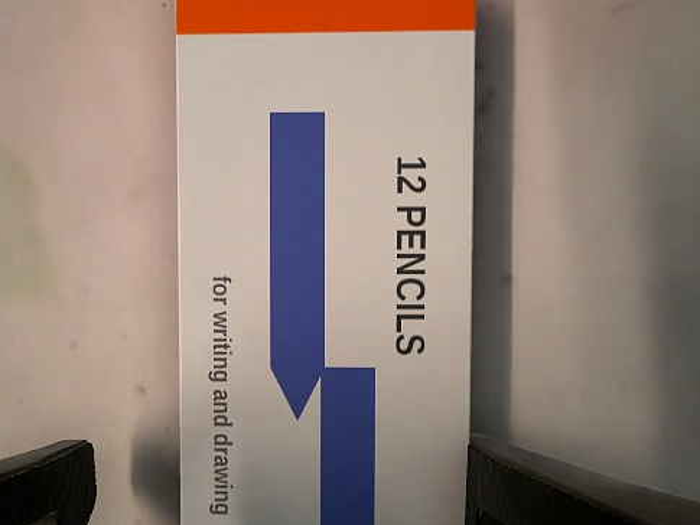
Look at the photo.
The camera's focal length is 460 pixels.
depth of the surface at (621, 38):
98 mm.
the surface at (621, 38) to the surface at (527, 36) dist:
18 mm.
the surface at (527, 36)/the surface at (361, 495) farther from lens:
The surface at (527, 36).
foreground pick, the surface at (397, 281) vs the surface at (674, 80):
The surface at (397, 281).
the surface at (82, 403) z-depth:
86 mm.
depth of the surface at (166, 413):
88 mm.
